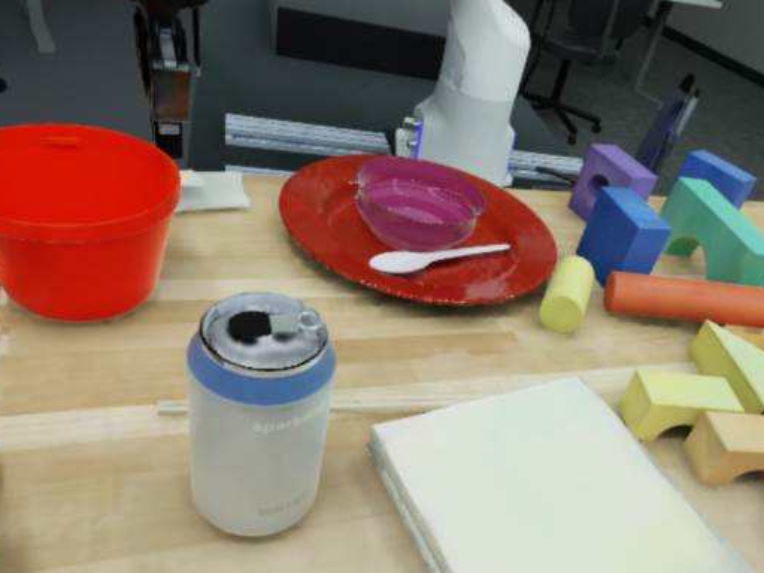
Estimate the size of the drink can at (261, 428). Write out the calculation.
True span ≈ 12.5 cm
Edges: (261, 292), (261, 535)
Apparent span = 535 - 292 = 243 px
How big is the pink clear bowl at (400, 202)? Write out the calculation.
True span ≈ 10.8 cm
Edges: (358, 186), (475, 226)
Apparent span = √((475 - 358)² + (226 - 186)²) = 124 px
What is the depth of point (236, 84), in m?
1.15
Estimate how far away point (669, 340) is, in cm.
58.9
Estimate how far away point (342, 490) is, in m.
0.39
